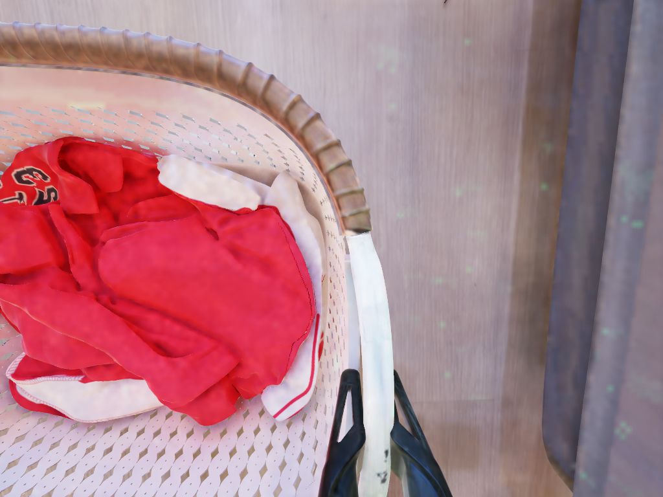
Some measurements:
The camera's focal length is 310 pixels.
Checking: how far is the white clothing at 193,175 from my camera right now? around 7.5 inches
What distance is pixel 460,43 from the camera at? around 9.6 inches
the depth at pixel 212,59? around 3.5 inches
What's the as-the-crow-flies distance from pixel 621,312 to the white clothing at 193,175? around 9.6 inches
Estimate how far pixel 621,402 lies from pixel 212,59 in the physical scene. around 9.1 inches
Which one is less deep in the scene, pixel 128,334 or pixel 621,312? pixel 621,312
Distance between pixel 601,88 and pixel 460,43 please around 4.3 inches
